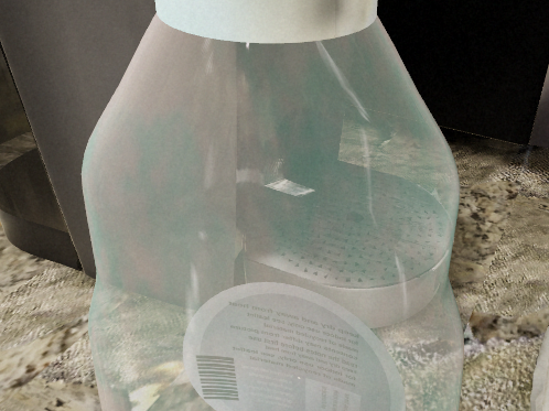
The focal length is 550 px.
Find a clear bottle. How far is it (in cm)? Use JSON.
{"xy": [324, 235], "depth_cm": 8.6}
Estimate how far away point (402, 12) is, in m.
0.443
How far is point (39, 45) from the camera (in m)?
0.237
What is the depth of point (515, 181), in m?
0.447
